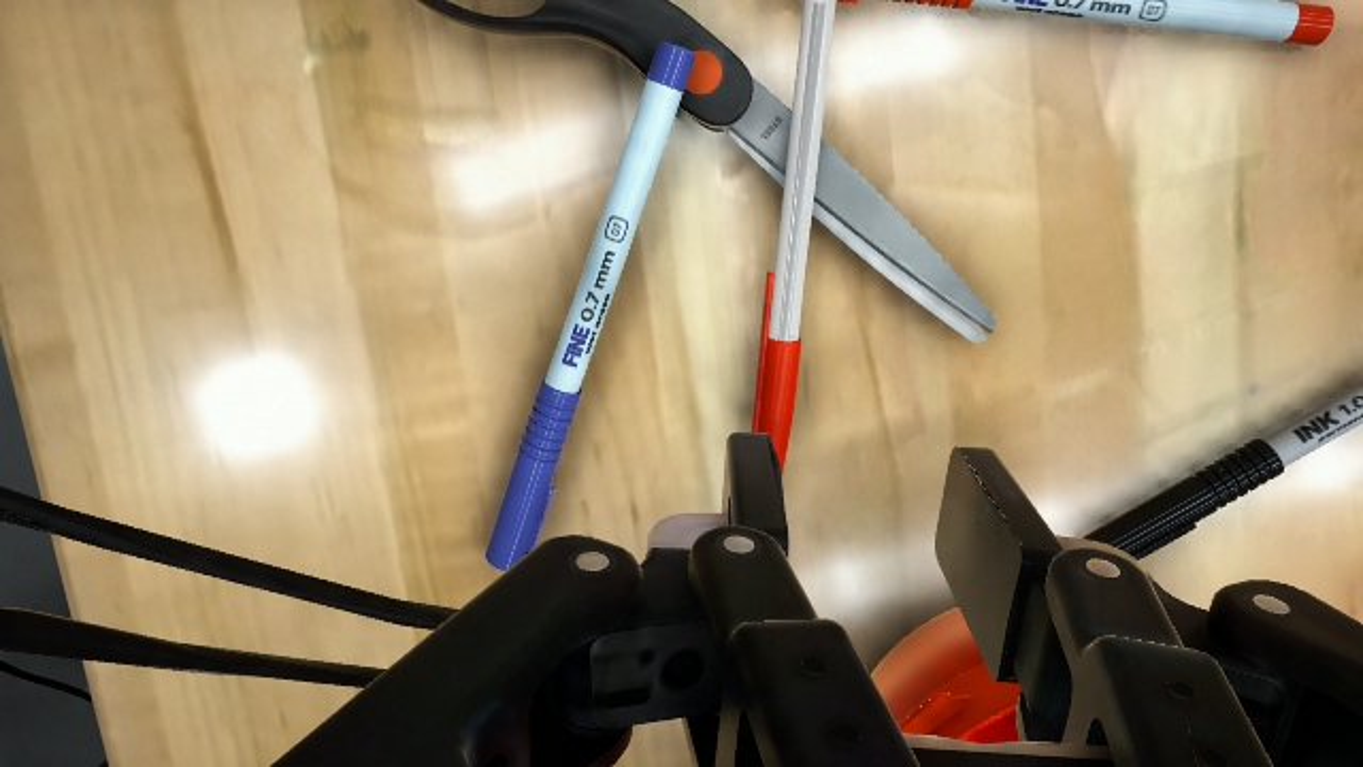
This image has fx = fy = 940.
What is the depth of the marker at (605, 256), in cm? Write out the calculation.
Actual size ~ 8.8 cm
Edges: (559, 389), (678, 47)
Size in the image = sqrt((678 - 559)**2 + (389 - 47)**2) = 362 px
Distance = focal length * actual size / size in the image = 940 * 8.8 / 362 = 22.9 cm
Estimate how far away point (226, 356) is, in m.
0.255
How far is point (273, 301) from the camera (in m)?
0.252
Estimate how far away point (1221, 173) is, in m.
0.245
